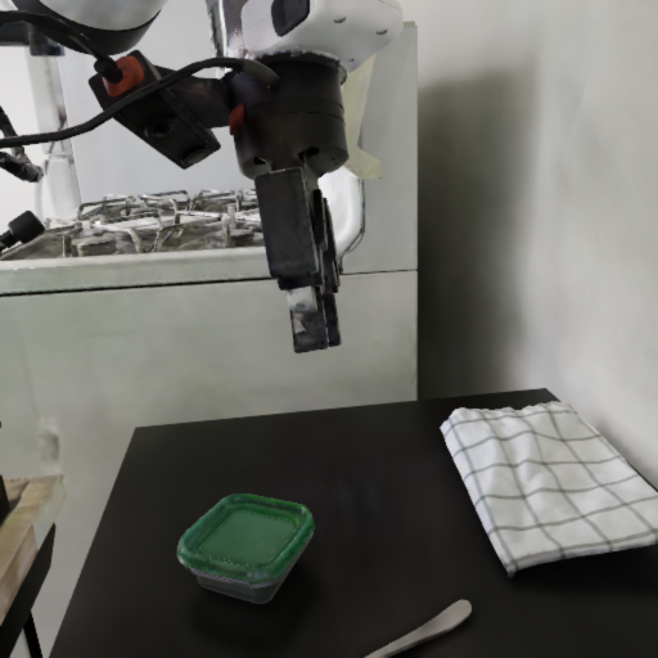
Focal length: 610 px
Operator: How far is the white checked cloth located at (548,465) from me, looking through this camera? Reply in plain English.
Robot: The white checked cloth located at (548,465) sits about 56.3 cm away.
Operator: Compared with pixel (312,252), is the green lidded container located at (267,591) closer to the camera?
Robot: nope
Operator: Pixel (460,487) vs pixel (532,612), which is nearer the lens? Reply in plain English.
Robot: Pixel (532,612) is in front.
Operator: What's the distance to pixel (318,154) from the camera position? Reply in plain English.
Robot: 38.2 cm.
